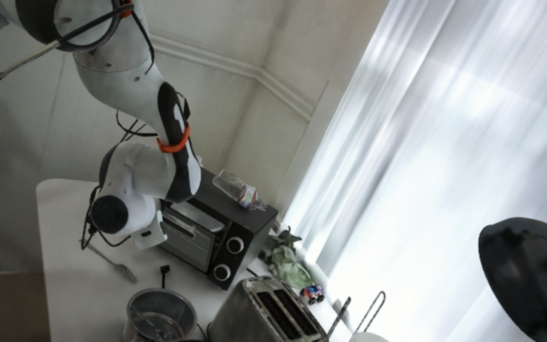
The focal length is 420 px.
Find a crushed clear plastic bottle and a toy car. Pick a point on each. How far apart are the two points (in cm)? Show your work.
Crushed clear plastic bottle: at (243, 197), depth ≈ 119.4 cm
Toy car: at (314, 290), depth ≈ 126.9 cm
Gap in the image plane ≈ 35.5 cm
Depth gap = 126.9 - 119.4 = 7.5 cm
Total distance = √(gap in the image plane² + depth gap²) = √(35.5² + 7.5²) = 36.3 cm
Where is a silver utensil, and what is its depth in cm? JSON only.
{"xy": [120, 268], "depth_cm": 106.5}
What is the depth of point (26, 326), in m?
1.669
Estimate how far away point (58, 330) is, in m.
0.855
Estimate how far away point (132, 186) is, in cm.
77.8
